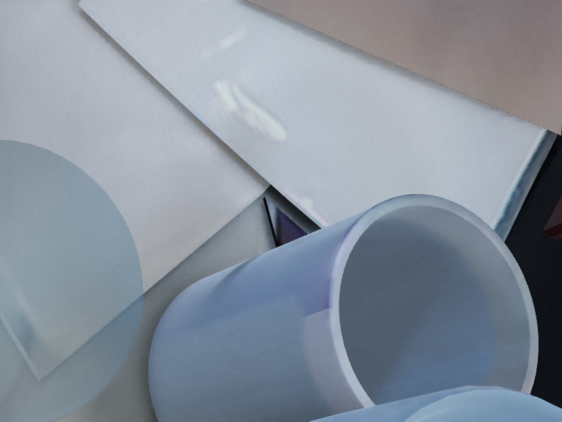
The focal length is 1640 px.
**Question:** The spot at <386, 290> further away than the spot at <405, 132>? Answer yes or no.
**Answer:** no

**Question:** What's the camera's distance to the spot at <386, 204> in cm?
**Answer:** 63.6

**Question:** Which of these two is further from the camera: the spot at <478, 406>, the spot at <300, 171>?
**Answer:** spot at <300, 171>

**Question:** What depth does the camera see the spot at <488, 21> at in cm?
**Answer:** 88.0

